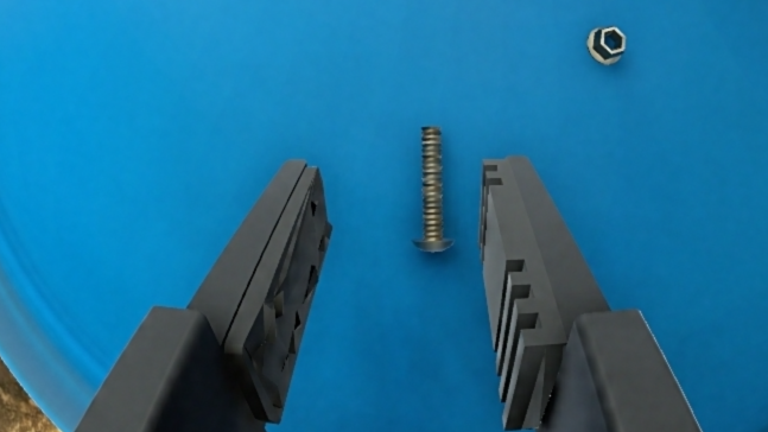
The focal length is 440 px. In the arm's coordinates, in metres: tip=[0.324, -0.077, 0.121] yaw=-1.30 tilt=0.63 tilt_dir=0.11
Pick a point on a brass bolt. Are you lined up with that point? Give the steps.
Brass bolt: pixel (431, 241)
Spot straight below the gripper: (398, 210)
Error right in the picture ≈ 0.006 m
Error up in the picture ≈ -0.007 m
Picture right, in the arm's axes = (cos(yaw), sin(yaw)) = (cos(-1.30), sin(-1.30)) = (0.267, -0.964)
Picture up, in the arm's axes = (-sin(yaw), cos(yaw)) = (0.964, 0.267)
Move = error right * picture right + error up * picture up = 0.006 * (0.267, -0.964) + (-0.007) * (0.964, 0.267) = (-0.005, -0.008) m
Goal = tip + move = (0.324, -0.077) + (-0.005, -0.008) = (0.319, -0.085) m
Distance to move = sqrt((-0.005)^2 + (-0.008)^2) = 0.009 m
Lined up (within 0.02 m)? 0.009 < 0.02, so yes
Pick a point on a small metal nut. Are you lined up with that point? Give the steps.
Small metal nut: pixel (597, 39)
Spot straight below the gripper: (398, 210)
Error right in the picture ≈ 0.047 m
Error up in the picture ≈ 0.040 m
Picture right, in the arm's axes = (cos(yaw), sin(yaw)) = (cos(-1.30), sin(-1.30)) = (0.267, -0.964)
Picture up, in the arm's axes = (-sin(yaw), cos(yaw)) = (0.964, 0.267)
Move = error right * picture right + error up * picture up = 0.047 * (0.267, -0.964) + 0.040 * (0.964, 0.267) = (0.051, -0.035) m
Goal = tip + move = (0.324, -0.077) + (0.051, -0.035) = (0.375, -0.112) m
Distance to move = sqrt(0.051^2 + (-0.035)^2) = 0.062 m
Lined up (within 0.02 m)? 0.062 >= 0.02, so no
